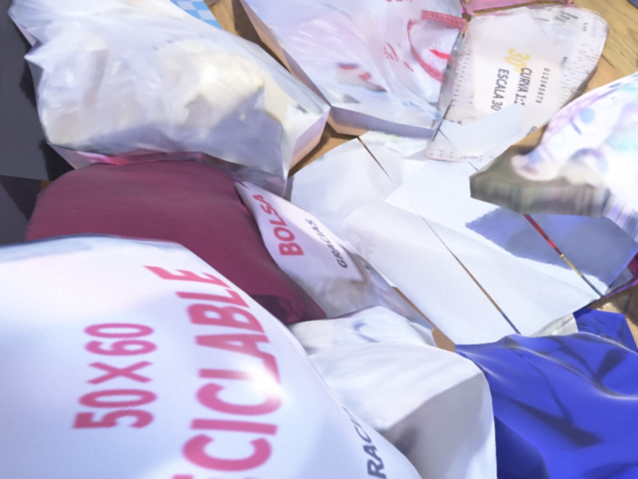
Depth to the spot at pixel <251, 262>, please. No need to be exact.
The depth is 21 inches.
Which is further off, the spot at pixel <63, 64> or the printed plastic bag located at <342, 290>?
The spot at pixel <63, 64> lies farther out.
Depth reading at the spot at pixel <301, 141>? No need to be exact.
29 inches from the camera.
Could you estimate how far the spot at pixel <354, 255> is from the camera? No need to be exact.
I'd say 23 inches.
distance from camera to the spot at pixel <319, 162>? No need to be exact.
The camera is 30 inches from the spot at pixel <319, 162>.
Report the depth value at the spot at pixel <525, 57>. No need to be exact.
Estimated at 34 inches.
